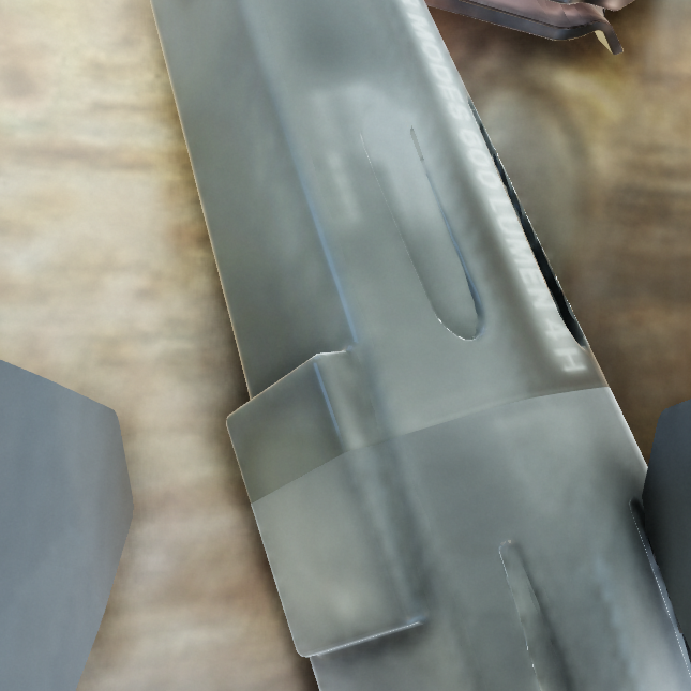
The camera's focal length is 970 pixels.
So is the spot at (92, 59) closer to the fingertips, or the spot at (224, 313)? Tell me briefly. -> The spot at (224, 313) is nearest.
